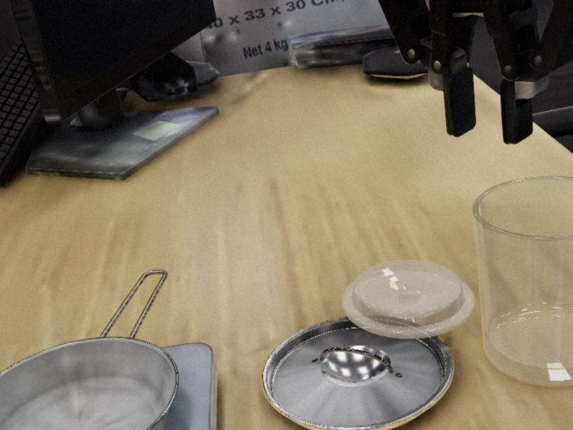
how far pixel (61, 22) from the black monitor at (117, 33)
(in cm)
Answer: 11.3 centimeters
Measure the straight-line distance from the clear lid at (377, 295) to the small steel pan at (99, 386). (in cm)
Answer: 19.1 centimeters
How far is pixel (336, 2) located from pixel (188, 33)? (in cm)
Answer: 33.1 centimeters
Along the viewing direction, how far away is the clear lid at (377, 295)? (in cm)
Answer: 54.4 centimeters
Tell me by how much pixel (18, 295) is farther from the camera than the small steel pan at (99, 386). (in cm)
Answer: 18.8 centimeters
